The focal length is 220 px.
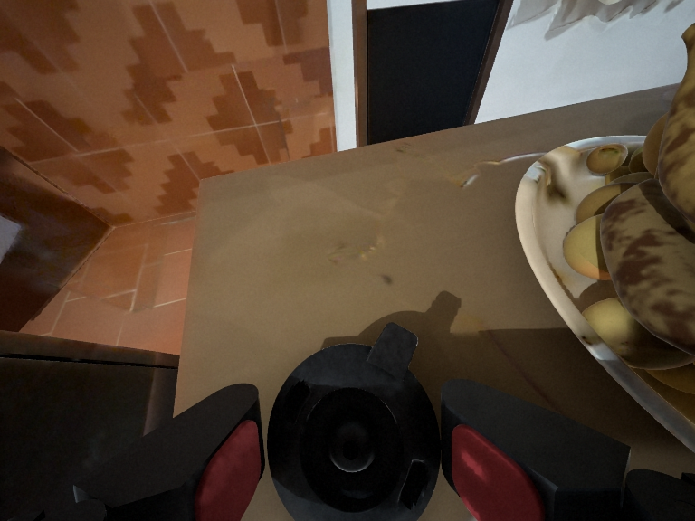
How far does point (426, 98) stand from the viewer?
0.506 m

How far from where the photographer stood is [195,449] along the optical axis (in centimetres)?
7.7

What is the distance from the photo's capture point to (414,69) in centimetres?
45.9

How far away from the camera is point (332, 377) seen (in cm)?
11.0

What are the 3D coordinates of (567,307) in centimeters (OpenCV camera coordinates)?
(13.7, 3.0, 13.4)

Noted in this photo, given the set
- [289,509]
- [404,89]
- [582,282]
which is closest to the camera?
[289,509]

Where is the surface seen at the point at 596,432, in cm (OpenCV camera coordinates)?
(8.8, 6.1, 7.6)

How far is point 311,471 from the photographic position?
10.3 centimetres

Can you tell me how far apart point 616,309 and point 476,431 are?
0.393 feet

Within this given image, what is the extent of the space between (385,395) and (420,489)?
4.3 cm

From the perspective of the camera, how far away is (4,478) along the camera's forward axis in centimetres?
16.7

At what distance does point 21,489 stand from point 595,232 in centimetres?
48.8

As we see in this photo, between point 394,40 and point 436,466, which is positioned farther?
point 394,40

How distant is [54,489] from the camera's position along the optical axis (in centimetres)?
18.8

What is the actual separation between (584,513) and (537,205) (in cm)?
22.1

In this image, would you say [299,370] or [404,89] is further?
[404,89]

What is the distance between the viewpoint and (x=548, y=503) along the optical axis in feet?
0.204
